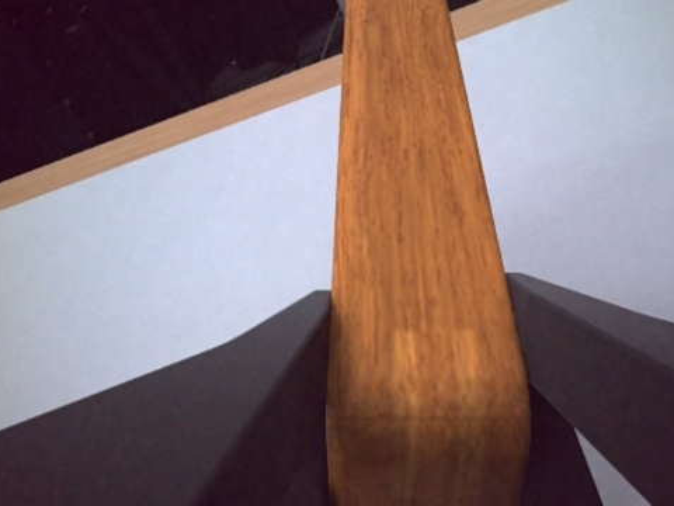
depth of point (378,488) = 8.2 centimetres
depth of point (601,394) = 5.9 centimetres
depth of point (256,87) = 57.1 centimetres
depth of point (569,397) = 6.7 centimetres
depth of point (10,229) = 50.1 centimetres
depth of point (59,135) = 190.3 centimetres
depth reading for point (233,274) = 36.4 centimetres
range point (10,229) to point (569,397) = 49.0 centimetres
